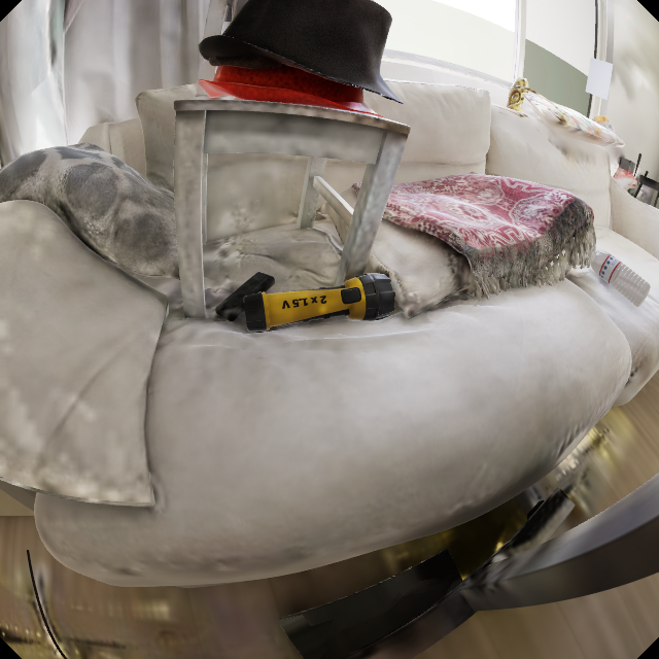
is the camera less than 100 centimeters away from the red patterned folded cloth near (506, 237)
yep

is the camera less than 18 centimeters away from the remote control near (233, 306)
nope

is the camera less than 50 centimeters away from the black hat near (296, 37)
yep

